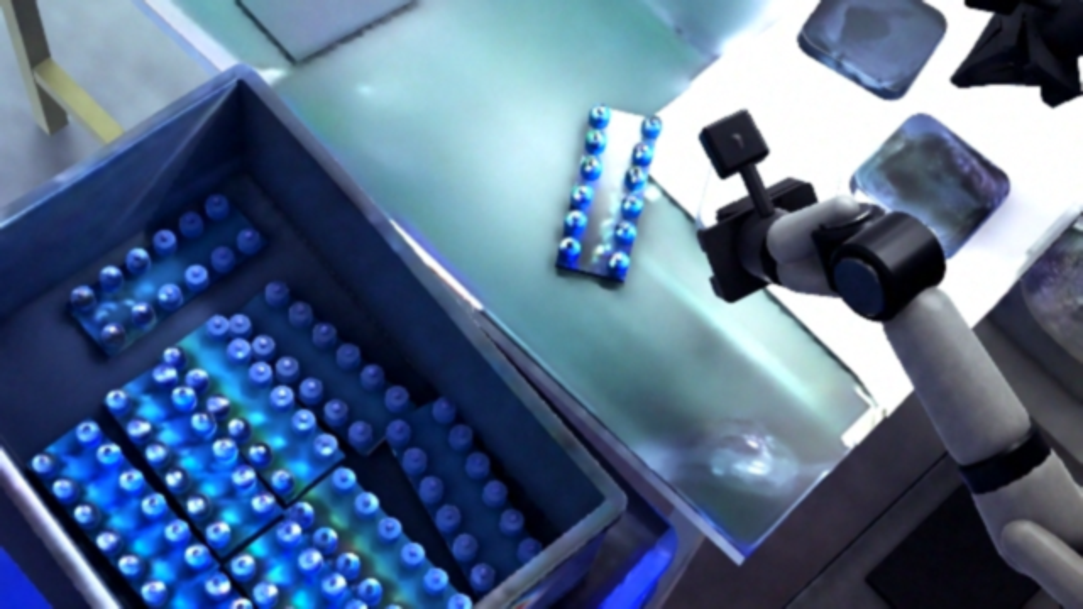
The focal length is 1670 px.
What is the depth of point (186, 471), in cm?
133.8
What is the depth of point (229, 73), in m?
1.372
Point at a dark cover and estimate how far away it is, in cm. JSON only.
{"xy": [911, 36], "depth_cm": 160.2}
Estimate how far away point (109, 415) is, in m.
1.372
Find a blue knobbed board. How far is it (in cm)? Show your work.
Position in the image: (188, 263)
Opposite edges: (84, 330), (243, 216)
Apparent size = √((243 - 84)² + (330 - 216)²) = 196 px
Real size ≈ 16.7 cm
Distance = focal length · real size / apparent size = 1670 · 16.7 / 196 = 142.3 cm
